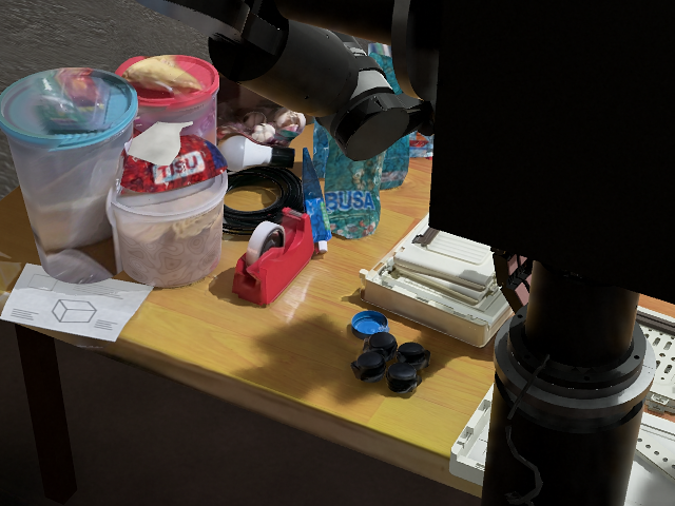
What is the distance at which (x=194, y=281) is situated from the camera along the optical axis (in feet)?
7.125

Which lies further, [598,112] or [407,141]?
[407,141]

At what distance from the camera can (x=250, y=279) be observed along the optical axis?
2111mm

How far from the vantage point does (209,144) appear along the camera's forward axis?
210.6cm

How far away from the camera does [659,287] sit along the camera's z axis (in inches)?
49.41

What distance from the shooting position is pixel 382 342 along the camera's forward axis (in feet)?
6.616

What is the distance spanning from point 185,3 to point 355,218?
3.123ft

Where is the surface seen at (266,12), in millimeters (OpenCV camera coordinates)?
(-80, -270, 1490)

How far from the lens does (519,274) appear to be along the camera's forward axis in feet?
6.585

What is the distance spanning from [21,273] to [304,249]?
0.466 m

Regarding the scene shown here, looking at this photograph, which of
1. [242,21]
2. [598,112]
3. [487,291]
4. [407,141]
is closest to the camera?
[598,112]

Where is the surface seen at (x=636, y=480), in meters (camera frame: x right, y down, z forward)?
(0.406, 0.309, 1.809)

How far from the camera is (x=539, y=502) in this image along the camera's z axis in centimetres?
149.7

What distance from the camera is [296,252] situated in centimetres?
217.8

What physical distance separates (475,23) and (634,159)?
0.188 m

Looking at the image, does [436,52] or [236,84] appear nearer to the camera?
[436,52]

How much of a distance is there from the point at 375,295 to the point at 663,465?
0.541 m
